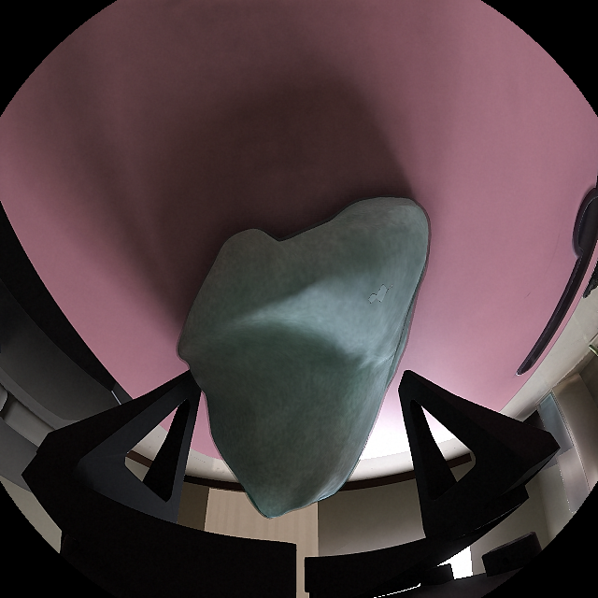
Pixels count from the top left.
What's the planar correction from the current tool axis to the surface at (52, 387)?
15.7 inches to the left / 5.6 inches down
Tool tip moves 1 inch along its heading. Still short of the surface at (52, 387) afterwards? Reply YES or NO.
YES
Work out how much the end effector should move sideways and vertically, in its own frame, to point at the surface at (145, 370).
4.0 inches to the left / 0.7 inches down
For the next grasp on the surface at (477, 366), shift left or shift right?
right
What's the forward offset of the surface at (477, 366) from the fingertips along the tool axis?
about 0.7 inches
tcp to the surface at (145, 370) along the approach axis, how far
about 0.8 inches
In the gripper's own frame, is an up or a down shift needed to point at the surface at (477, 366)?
down
